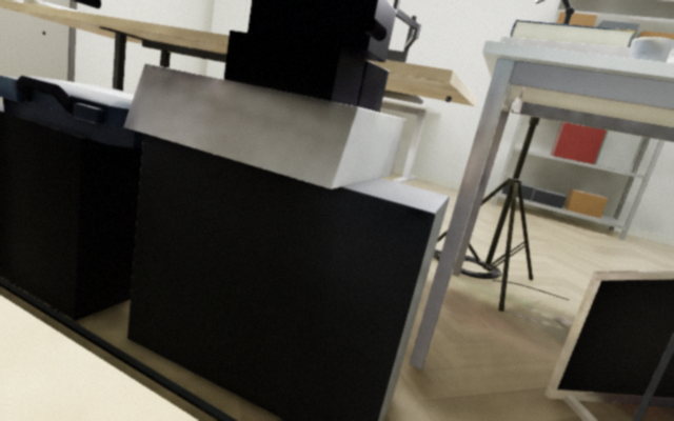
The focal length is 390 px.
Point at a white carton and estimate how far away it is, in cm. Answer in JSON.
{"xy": [330, 129], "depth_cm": 55.6}
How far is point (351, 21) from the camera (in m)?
0.536
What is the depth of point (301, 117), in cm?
57.5
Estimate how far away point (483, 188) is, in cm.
147.2
